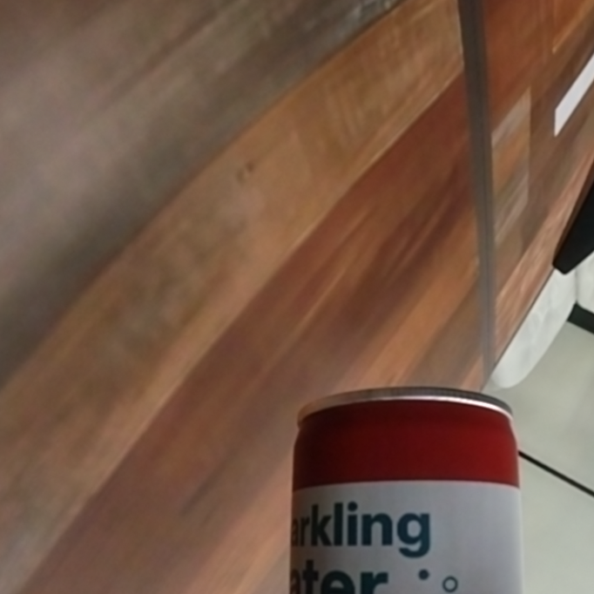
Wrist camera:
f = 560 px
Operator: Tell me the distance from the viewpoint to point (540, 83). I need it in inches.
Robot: Approximately 11.6 inches
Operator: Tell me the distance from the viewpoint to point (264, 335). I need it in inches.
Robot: Approximately 7.6 inches
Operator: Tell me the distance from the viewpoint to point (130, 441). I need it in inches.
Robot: Approximately 6.3 inches
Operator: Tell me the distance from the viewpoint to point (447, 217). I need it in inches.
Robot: Approximately 10.6 inches
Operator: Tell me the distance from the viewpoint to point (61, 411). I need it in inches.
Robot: Approximately 5.4 inches
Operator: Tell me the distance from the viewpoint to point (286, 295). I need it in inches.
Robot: Approximately 7.6 inches
